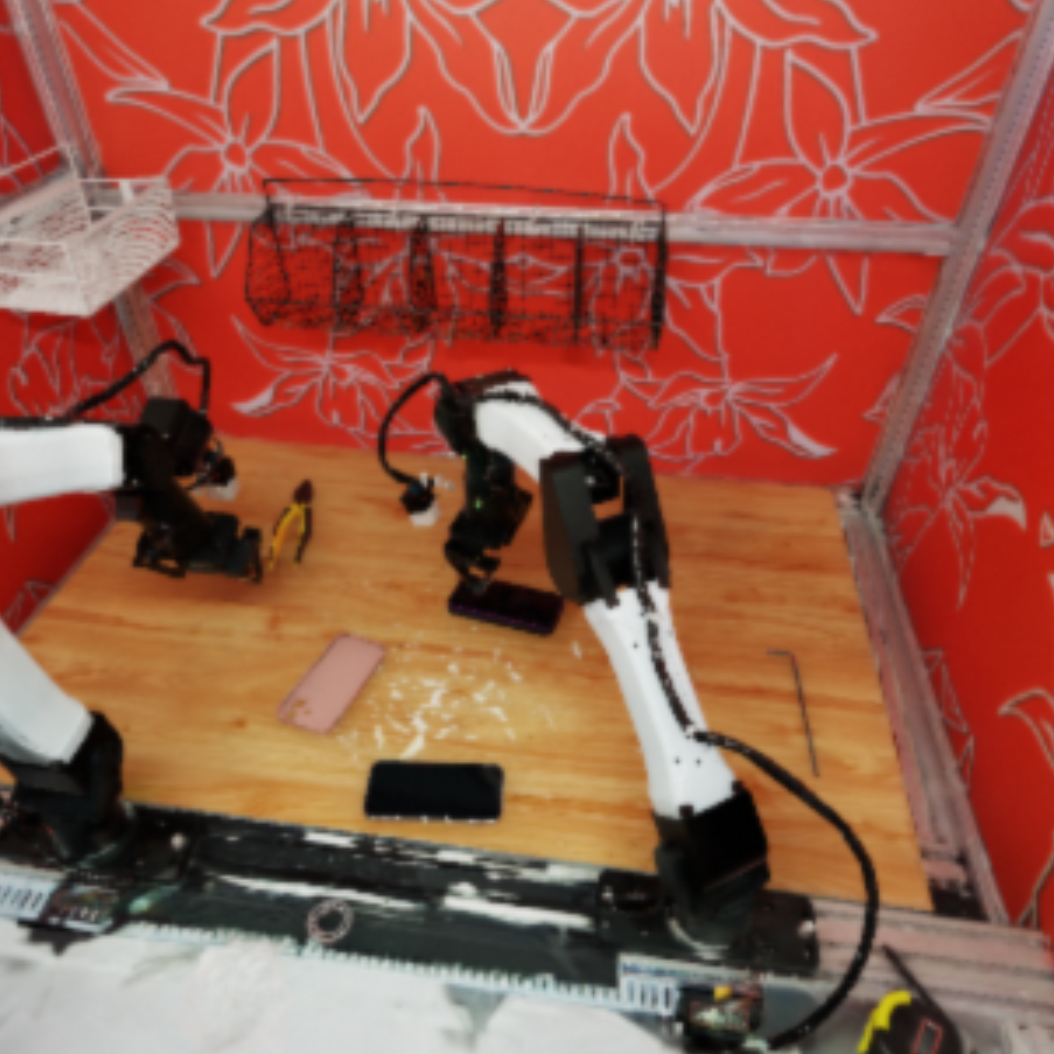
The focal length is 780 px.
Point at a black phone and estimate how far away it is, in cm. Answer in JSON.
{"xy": [541, 604], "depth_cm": 104.5}
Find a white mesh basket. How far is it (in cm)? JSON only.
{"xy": [61, 285], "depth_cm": 99.9}
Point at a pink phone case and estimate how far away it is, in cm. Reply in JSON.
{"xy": [351, 653], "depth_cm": 100.1}
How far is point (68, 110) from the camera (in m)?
1.048
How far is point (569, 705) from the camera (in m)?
0.941
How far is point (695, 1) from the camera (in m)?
0.900
